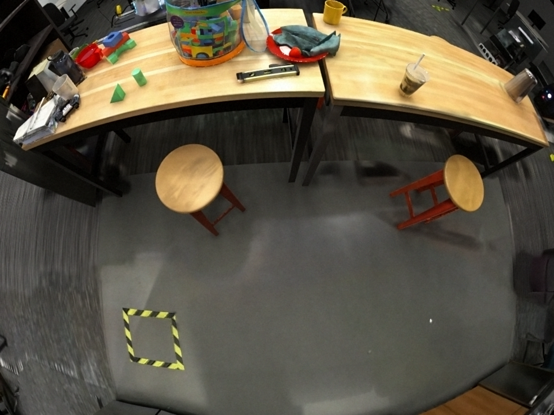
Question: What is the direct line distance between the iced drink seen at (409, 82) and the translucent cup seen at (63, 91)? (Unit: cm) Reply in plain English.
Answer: Approximately 143.4 centimetres.

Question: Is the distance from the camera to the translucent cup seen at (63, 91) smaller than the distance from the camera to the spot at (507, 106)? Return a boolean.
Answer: True

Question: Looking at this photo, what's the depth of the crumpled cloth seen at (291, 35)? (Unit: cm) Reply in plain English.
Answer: Looks like 77.2 centimetres.

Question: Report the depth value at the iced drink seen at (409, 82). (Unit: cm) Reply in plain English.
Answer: Roughly 67.9 centimetres from the viewpoint.

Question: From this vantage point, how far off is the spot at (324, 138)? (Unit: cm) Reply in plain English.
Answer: Looks like 104.4 centimetres.

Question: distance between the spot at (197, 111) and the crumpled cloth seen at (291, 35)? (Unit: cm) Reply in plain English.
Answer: 48.5 centimetres or so.

